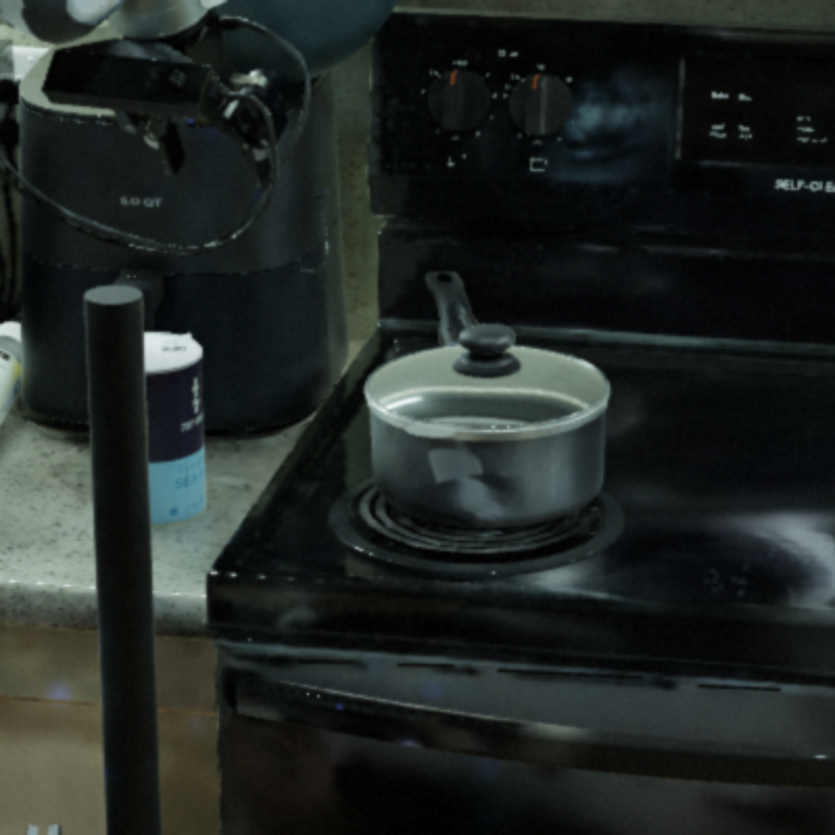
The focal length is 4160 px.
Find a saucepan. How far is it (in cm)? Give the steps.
Location: (468, 481)
Edge pixels: (374, 468), (603, 468)
Size in pixels = 603 - 374 = 229 px
Physical size ≈ 17.8 cm
Distance from the camera = focal length * physical size / size in pixels = 4160 * 17.8 / 229 = 323.4 cm
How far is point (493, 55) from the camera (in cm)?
355.0
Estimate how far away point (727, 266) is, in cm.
357.1
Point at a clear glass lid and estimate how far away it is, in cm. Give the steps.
Location: (441, 376)
Edge pixels: (367, 382), (607, 382)
Size in pixels = 607 - 367 = 240 px
Physical size ≈ 18.8 cm
Distance from the camera = focal length * physical size / size in pixels = 4160 * 18.8 / 240 = 325.9 cm
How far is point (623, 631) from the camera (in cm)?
306.9
